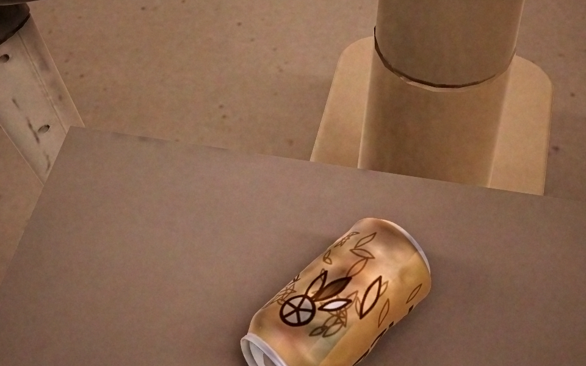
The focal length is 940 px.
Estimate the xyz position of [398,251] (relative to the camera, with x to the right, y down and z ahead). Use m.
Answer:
(0.063, 0.041, 0.567)

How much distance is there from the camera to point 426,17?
921 millimetres

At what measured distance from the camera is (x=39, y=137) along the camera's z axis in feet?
3.118

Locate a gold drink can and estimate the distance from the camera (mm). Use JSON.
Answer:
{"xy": [289, 331], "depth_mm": 533}

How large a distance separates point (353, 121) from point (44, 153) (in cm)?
61.1

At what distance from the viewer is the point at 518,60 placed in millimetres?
1525

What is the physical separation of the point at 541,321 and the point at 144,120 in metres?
1.334

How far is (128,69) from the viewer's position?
1.924 metres

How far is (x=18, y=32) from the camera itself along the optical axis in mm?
914

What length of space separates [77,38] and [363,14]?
23.74 inches

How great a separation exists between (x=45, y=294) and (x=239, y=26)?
142.4 centimetres

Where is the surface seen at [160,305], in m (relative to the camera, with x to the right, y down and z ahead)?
(-0.087, 0.080, 0.617)

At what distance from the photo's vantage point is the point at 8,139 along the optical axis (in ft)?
5.978

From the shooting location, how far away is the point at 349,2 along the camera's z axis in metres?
2.026

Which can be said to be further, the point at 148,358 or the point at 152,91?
the point at 152,91

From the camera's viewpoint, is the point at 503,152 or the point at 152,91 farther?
the point at 152,91

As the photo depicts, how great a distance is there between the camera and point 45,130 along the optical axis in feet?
3.126

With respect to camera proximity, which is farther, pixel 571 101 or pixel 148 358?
pixel 571 101
